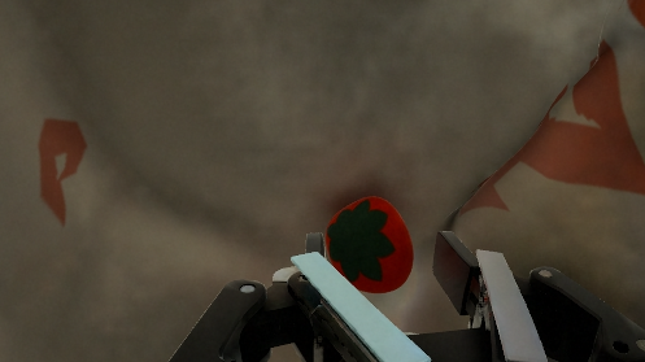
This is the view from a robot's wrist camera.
Aiming the tool tip at the surface at (409, 299) without moving forward requires 3.0 centimetres right and 5.0 centimetres down.
Aiming the tool tip at the surface at (458, 193) without moving forward requires 4.8 centimetres right and 1.9 centimetres up.
Aiming the tool tip at the surface at (422, 197) without moving forward requires 2.8 centimetres right and 1.7 centimetres up.
The approach depth from the fingertips to the surface at (409, 299) is about 3.5 centimetres.
